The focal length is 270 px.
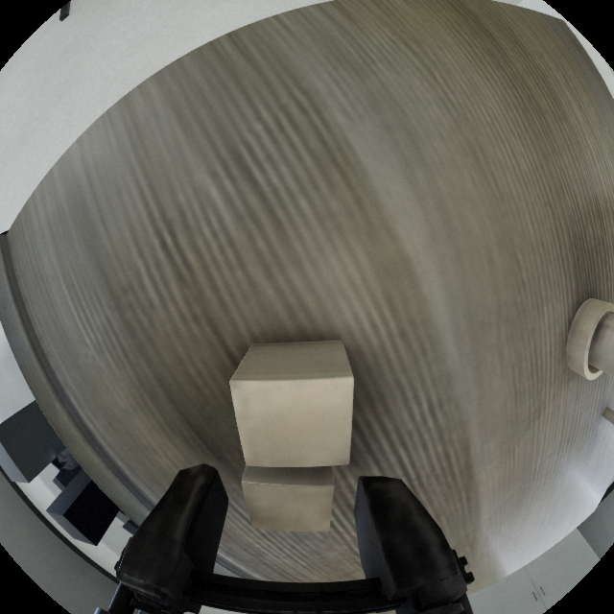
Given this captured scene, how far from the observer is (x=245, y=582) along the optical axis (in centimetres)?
4.2

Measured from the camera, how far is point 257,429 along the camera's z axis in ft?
0.212

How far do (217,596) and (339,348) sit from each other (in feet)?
0.269

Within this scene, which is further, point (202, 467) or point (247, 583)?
point (202, 467)

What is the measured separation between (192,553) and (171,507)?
16mm

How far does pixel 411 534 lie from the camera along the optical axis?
49mm

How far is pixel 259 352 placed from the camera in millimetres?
80

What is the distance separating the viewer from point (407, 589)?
33 mm

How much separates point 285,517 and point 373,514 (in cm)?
3.4

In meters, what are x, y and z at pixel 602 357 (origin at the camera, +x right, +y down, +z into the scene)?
(0.137, 0.023, 0.066)

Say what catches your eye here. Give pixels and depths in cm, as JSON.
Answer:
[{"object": "pale ring", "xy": [577, 350], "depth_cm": 8.0}]

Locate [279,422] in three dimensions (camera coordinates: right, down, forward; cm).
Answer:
(-0.7, 3.0, 6.4)

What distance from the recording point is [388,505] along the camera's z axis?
61 millimetres

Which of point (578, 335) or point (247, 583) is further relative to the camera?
point (578, 335)

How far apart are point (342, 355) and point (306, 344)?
0.57 inches

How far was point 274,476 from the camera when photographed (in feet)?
0.238

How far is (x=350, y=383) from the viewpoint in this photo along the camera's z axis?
61 millimetres
